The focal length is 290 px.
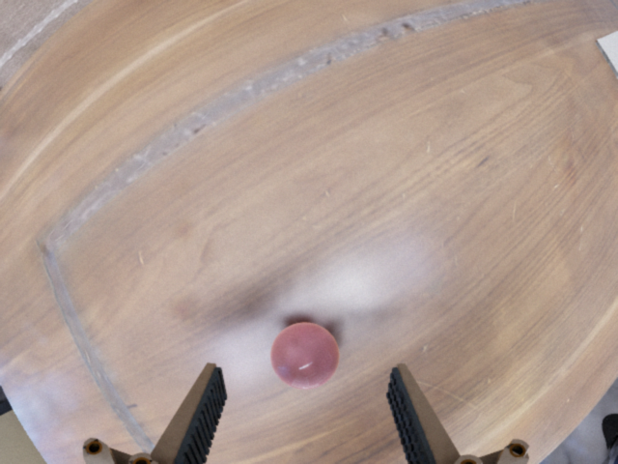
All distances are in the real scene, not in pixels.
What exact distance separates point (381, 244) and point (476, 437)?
19.8cm

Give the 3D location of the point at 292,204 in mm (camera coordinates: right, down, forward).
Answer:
(-11, -18, 191)

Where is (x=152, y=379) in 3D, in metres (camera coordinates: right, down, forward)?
(-0.122, 0.114, 0.183)

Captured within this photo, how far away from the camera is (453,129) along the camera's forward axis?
0.640 ft

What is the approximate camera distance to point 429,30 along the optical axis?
201 mm

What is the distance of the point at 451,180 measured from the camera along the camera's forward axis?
19.3cm

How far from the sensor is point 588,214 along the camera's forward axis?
19.2 centimetres

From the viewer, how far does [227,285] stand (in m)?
0.19

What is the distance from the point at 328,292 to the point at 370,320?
35 millimetres

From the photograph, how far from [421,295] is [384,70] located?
0.17m

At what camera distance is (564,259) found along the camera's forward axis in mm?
189

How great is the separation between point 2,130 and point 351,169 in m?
0.41

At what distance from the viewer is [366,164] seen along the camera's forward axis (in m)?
0.19

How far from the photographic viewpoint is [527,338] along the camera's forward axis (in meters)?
0.18

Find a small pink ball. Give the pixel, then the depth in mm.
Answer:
(310, 362), 145 mm
